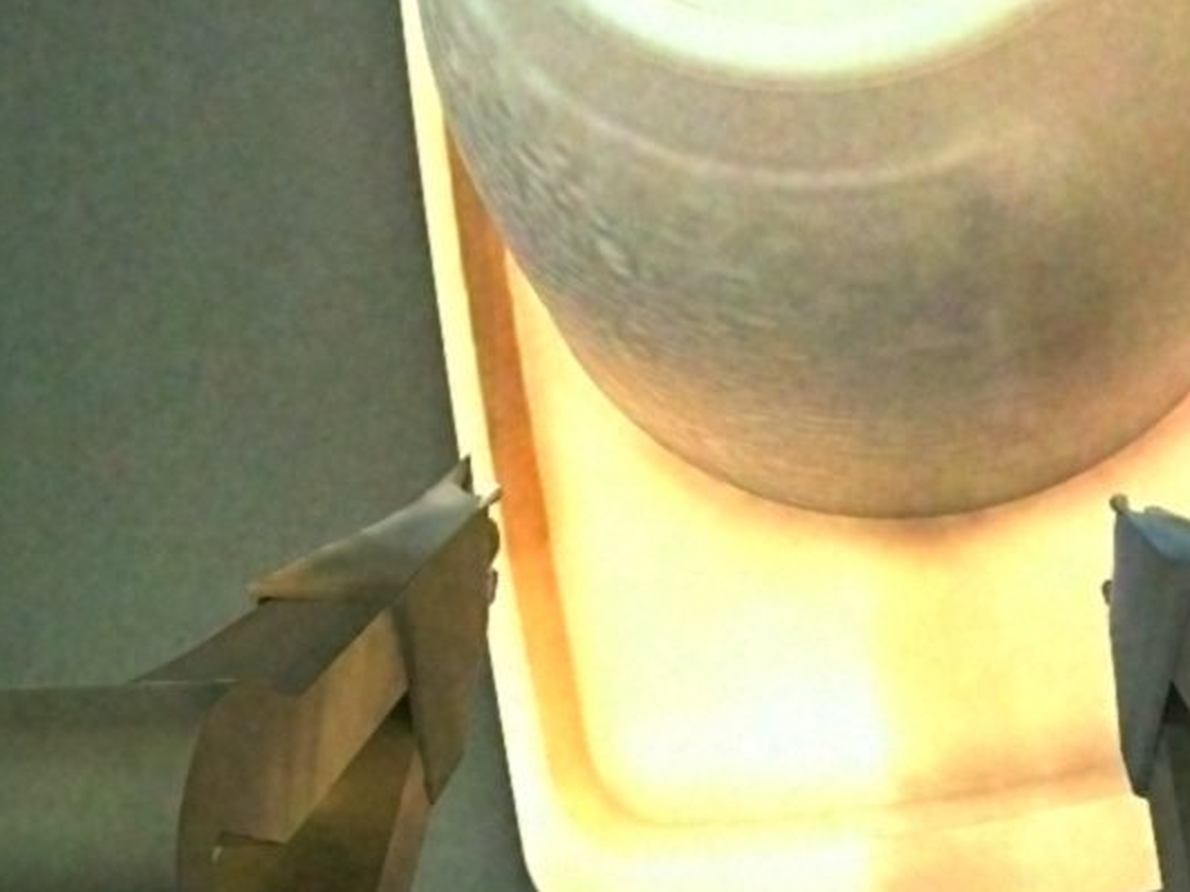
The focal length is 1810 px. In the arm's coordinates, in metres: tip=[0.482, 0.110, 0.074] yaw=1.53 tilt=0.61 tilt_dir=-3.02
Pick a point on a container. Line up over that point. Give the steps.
Container: at (713, 218)
Spot straight below the gripper: (869, 625)
Offset right in the image ~ -0.008 m
Offset up in the image ~ 0.033 m
Image right, in the arm's axes = (cos(yaw), sin(yaw)) = (cos(1.53), sin(1.53)) = (0.041, 0.999)
Image up, in the arm's axes = (-sin(yaw), cos(yaw)) = (-0.999, 0.041)
Move = offset right * image right + offset up * image up = -0.008 * (0.041, 0.999) + 0.033 * (-0.999, 0.041) = (-0.033, -0.007) m
New position = tip + move = (0.482, 0.110) + (-0.033, -0.007) = (0.449, 0.103) m
Distance to move = sqrt((-0.033)**2 + (-0.007)**2) = 0.034 m
Already lined up (within 0.02 m)? 0.034 >= 0.02, so no
